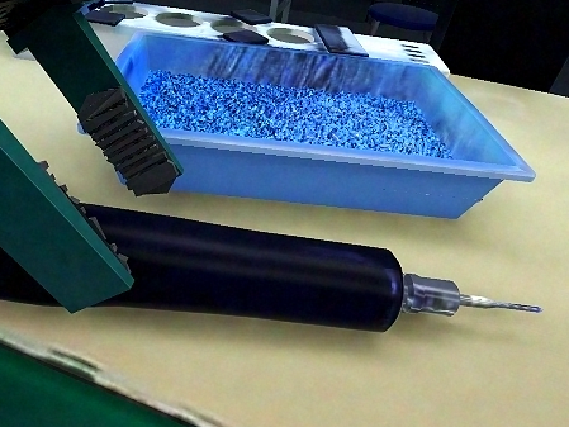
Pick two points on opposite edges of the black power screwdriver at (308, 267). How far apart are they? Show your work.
True size ≈ 3.3 cm
Opposite edges: (301, 323), (313, 238)
Size in pixels = √((313 - 301)² + (323 - 238)²) = 86 px
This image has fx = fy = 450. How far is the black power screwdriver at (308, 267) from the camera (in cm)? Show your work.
Depth = focal length × true size / size in pixels = 450 × 3.3 / 86 = 17.3 cm
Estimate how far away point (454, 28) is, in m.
0.54
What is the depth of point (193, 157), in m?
0.23
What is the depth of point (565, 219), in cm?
26.9
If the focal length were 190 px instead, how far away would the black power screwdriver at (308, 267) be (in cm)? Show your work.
Depth = focal length × true size / size in pixels = 190 × 3.3 / 86 = 7.3 cm
